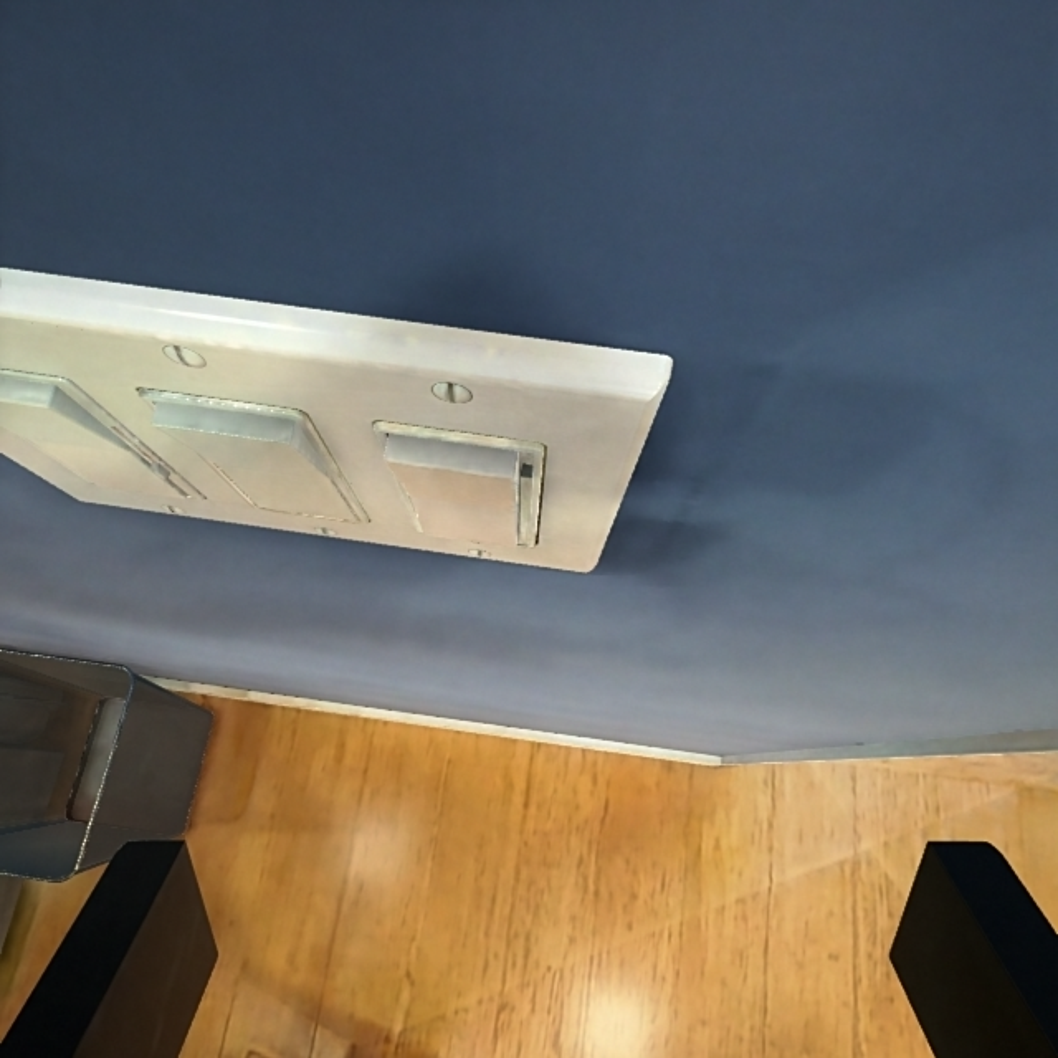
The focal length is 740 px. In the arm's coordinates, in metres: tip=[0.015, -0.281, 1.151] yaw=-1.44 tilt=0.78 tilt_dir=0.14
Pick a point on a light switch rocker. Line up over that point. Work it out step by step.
Light switch rocker: at (457, 490)
Spot straight below the gripper: (530, 775)
Offset right in the image ≈ -0.019 m
Offset up in the image ≈ 0.062 m
Image right, in the arm's axes = (cos(yaw), sin(yaw)) = (cos(-1.44), sin(-1.44)) = (0.130, -0.991)
Image up, in the arm's axes = (-sin(yaw), cos(yaw)) = (0.991, 0.130)
Move = offset right × image right + offset up × image up = -0.019 × (0.130, -0.991) + 0.062 × (0.991, 0.130) = (0.059, 0.027) m
Goal = tip + move = (0.015, -0.281) + (0.059, 0.027) = (0.074, -0.254) m
Distance to move = √(0.059² + 0.027²) = 0.065 m
Lined up already (within 0.02 m)? 0.065 ≥ 0.02, so no
